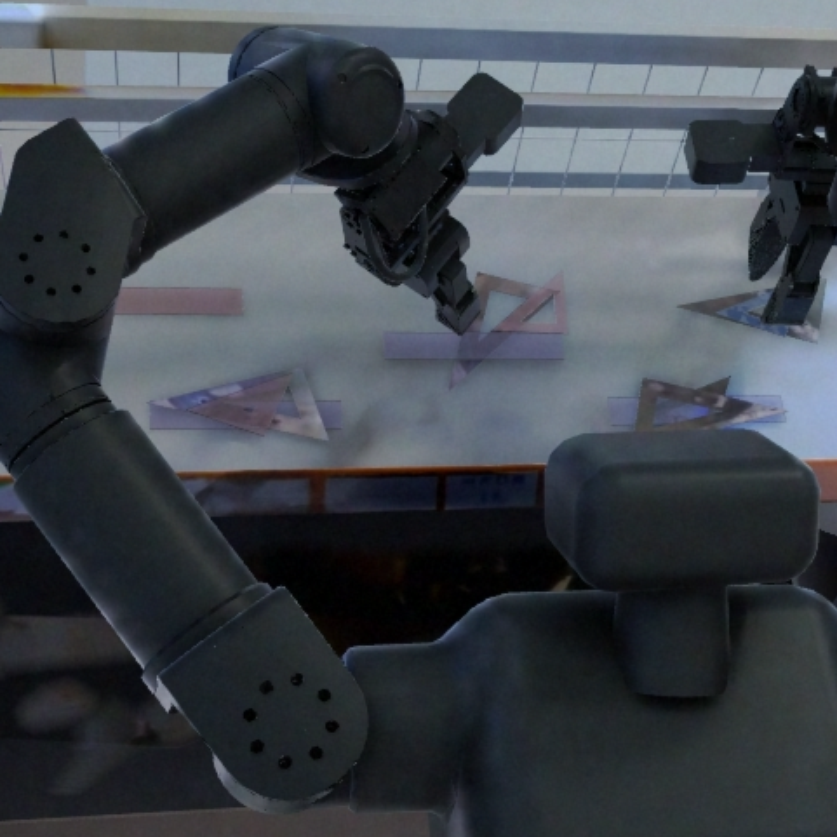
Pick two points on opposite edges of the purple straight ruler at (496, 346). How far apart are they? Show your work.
Actual size ≈ 15.9 cm
Edges: (385, 346), (563, 346)
Size in pixels = 563 - 385 = 178 px
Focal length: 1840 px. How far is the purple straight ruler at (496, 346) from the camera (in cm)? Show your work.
Depth = focal length * actual size / size in pixels = 1840 * 15.9 / 178 = 164.4 cm
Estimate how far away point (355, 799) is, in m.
1.072
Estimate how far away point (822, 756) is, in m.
1.063
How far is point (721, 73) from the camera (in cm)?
186.2
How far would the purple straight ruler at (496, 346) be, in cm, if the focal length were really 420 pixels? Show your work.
Depth = focal length * actual size / size in pixels = 420 * 15.9 / 178 = 37.5 cm
